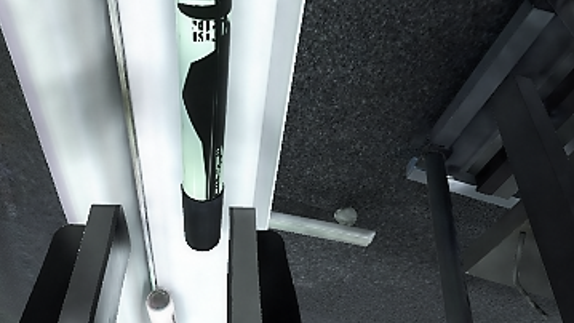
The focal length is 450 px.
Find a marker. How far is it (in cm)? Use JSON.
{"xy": [203, 163], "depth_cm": 17.3}
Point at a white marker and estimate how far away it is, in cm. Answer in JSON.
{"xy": [157, 303], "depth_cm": 27.5}
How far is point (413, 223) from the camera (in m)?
1.34
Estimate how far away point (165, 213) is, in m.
0.23
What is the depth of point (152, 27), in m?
0.16
